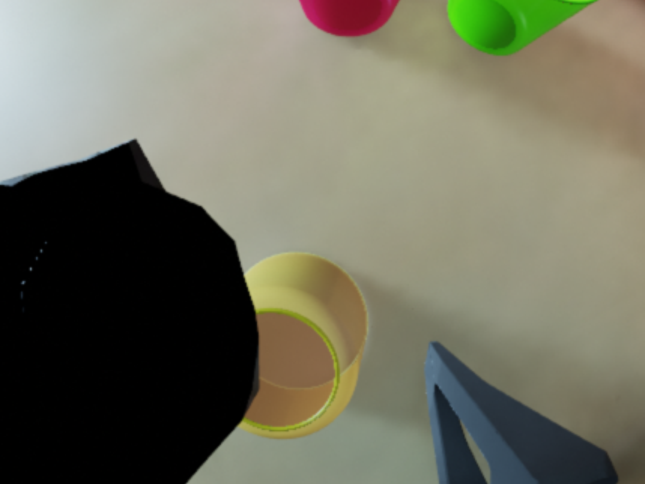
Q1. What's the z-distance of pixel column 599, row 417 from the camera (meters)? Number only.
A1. 0.201

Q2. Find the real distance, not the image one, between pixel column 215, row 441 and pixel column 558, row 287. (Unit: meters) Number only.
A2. 0.239

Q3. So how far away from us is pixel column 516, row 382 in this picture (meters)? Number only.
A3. 0.203

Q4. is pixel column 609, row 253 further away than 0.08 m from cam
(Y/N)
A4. Y

